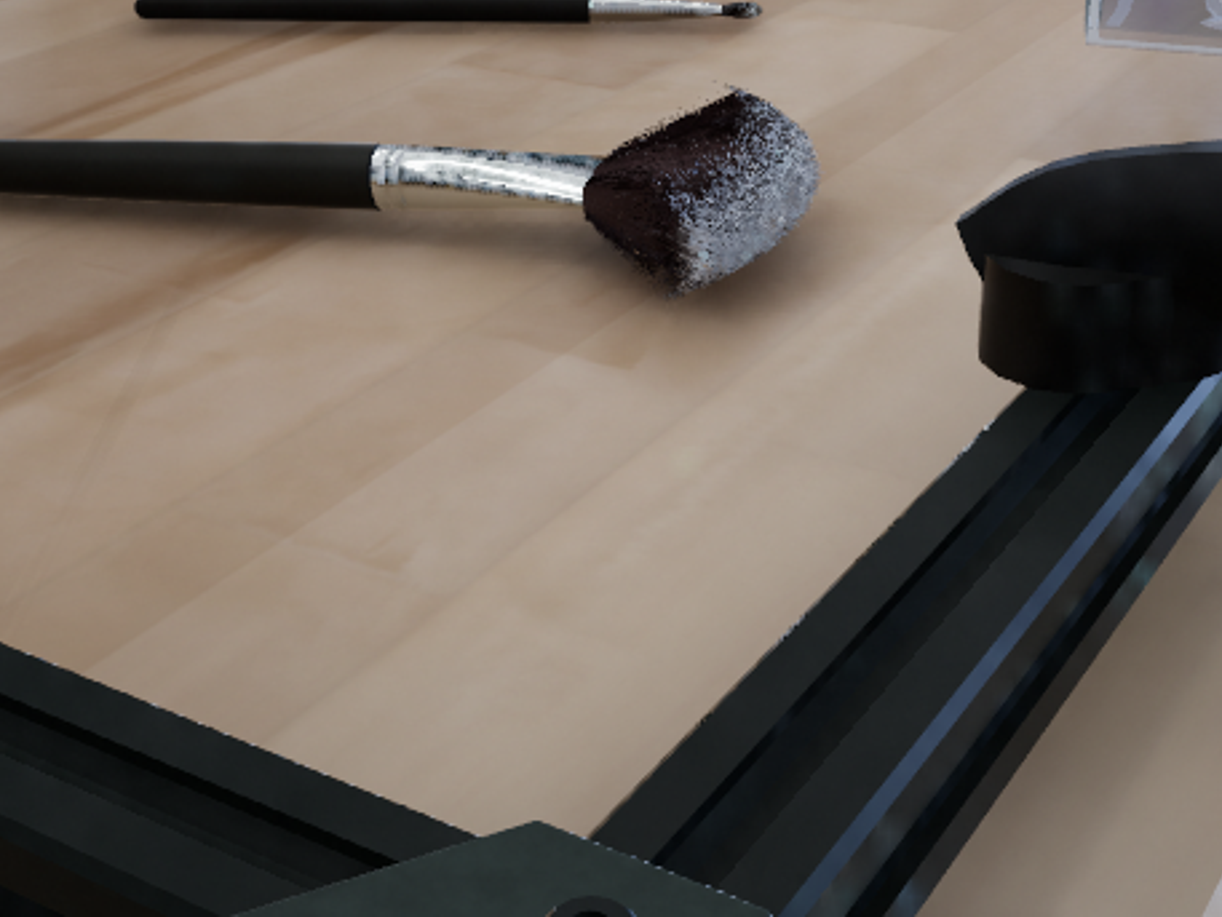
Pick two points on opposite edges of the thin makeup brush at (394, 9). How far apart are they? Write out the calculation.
True size ≈ 14.8 cm
Edges: (133, 9), (762, 9)
Size in the image = 762 − 133 = 629 px
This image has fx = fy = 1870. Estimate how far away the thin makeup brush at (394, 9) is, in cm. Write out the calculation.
Depth = focal length × true size / size in the image = 1870 × 14.8 / 629 = 44.0 cm
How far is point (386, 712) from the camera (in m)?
0.202
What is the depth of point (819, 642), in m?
0.177
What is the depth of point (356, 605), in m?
0.220
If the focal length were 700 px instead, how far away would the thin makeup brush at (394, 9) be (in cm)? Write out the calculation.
Depth = focal length × true size / size in the image = 700 × 14.8 / 629 = 16.5 cm
